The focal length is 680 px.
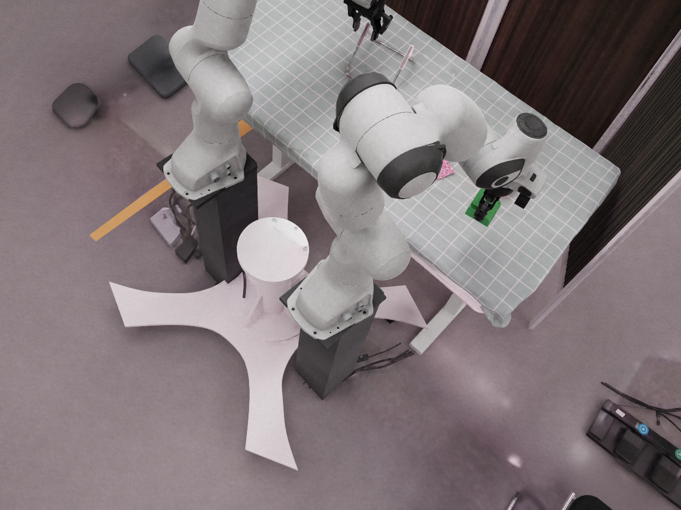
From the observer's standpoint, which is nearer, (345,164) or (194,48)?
(345,164)

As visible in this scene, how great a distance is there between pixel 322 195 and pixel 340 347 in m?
0.746

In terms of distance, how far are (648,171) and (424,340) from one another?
0.956 m

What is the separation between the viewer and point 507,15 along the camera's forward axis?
6.607 ft

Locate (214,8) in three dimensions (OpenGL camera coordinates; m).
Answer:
(-0.247, 0.485, -1.329)

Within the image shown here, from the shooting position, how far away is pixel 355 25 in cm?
192.2

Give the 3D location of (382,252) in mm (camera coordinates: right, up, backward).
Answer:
(82, 5, -1310)

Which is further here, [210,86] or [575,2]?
[575,2]

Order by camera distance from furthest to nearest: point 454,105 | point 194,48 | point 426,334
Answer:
point 426,334 → point 194,48 → point 454,105

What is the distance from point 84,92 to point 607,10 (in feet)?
6.474

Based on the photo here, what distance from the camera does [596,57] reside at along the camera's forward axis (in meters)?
1.988

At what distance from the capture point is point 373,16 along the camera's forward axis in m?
1.774

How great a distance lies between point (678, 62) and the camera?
1.790 m

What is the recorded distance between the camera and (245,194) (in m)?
1.922

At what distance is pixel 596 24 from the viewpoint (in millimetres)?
1897

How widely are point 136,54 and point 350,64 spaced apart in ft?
4.120

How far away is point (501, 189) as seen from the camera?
1.519 metres
